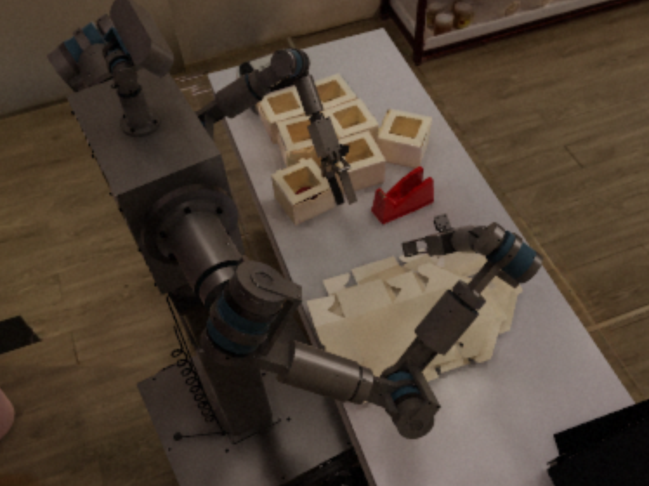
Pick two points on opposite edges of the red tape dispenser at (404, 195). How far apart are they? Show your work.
True span ≈ 18.7 cm
Edges: (373, 213), (433, 180)
Span in pixels = √((433 − 373)² + (213 − 180)²) = 68 px
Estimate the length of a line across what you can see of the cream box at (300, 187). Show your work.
True span ≈ 15.6 cm
Edges: (290, 166), (315, 216)
Span in pixels = √((315 − 290)² + (216 − 166)²) = 56 px
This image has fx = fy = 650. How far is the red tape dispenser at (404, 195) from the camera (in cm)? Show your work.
Distance from the camera = focal length × true span / span in pixels = 650 × 18.7 / 68 = 178.8 cm
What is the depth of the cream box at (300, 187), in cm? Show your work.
Distance from the camera = focal length × true span / span in pixels = 650 × 15.6 / 56 = 181.1 cm
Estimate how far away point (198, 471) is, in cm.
201.5
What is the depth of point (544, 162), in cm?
308.1
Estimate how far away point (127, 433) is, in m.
2.444
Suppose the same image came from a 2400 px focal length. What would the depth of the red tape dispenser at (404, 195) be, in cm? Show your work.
Distance from the camera = focal length × true span / span in pixels = 2400 × 18.7 / 68 = 660.0 cm
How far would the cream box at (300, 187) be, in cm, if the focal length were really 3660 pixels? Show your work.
Distance from the camera = focal length × true span / span in pixels = 3660 × 15.6 / 56 = 1019.6 cm
